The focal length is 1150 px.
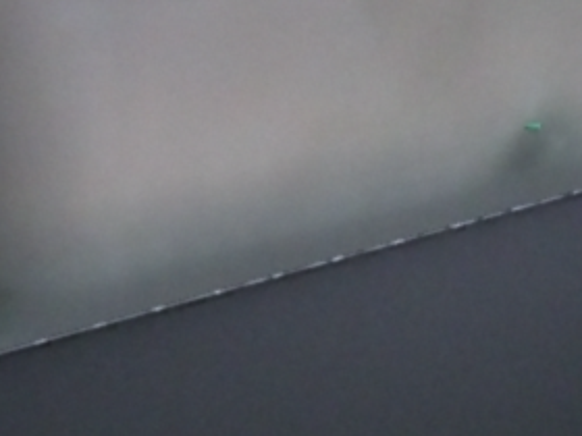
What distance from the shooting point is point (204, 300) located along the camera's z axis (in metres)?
1.09

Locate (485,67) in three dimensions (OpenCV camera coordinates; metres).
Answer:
(0.189, -0.147, 1.102)

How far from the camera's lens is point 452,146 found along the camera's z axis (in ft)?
3.71

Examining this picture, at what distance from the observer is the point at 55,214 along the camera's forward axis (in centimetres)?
98.0

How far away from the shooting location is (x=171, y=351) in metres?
1.10

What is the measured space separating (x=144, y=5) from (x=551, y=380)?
2.368 ft

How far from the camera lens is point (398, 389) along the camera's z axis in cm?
126.0

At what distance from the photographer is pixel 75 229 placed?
995 millimetres

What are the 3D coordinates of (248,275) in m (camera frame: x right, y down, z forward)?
(-0.039, 0.053, 1.097)

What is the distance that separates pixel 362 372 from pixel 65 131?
17.50 inches

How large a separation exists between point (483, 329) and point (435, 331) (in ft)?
0.22

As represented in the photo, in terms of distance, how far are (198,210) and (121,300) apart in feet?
0.34

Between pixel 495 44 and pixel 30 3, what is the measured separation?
44.7cm

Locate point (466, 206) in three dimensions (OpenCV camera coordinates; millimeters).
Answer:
(181, -11, 1177)

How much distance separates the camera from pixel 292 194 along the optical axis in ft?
3.52

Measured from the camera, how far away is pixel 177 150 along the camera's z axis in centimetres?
100.0

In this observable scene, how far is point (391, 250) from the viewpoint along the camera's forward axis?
116.1 centimetres
